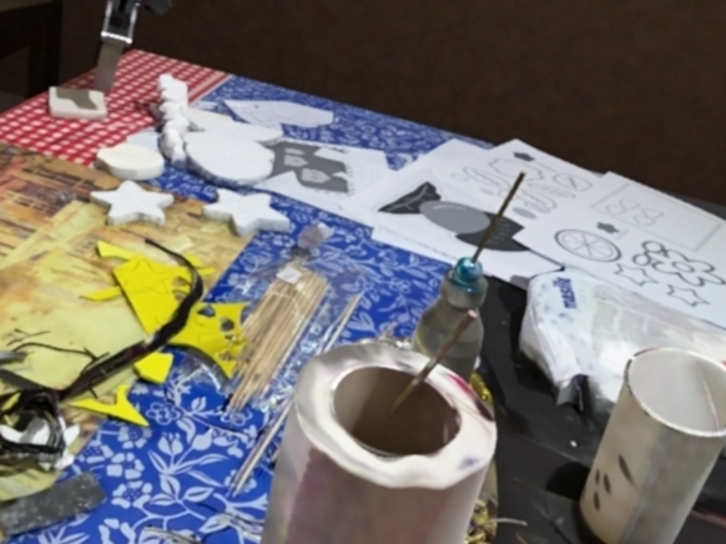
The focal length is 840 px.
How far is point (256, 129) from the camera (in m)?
1.001
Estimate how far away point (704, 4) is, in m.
2.196
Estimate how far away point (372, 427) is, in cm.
32.4
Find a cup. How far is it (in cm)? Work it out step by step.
Location: (694, 422)
Edges: (607, 543), (701, 355)
Apparent size = √((701 − 607)² + (543 − 355)²) = 210 px
True size ≈ 13.1 cm
Depth = focal length × true size / apparent size = 840 × 13.1 / 210 = 52.4 cm
